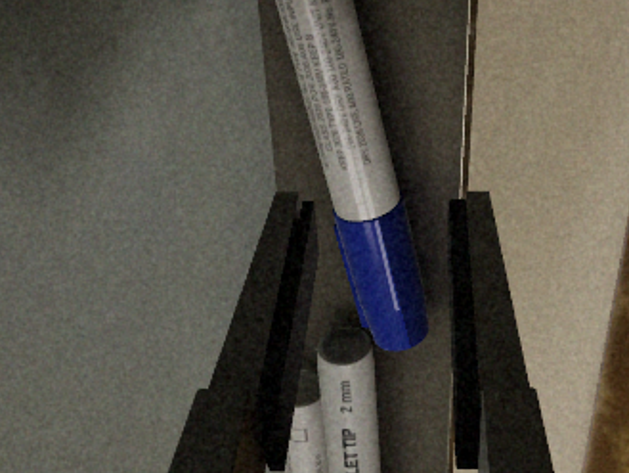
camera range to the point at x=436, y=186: 205 mm
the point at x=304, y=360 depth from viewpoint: 277 mm
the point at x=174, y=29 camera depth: 178 mm
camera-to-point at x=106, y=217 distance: 180 mm
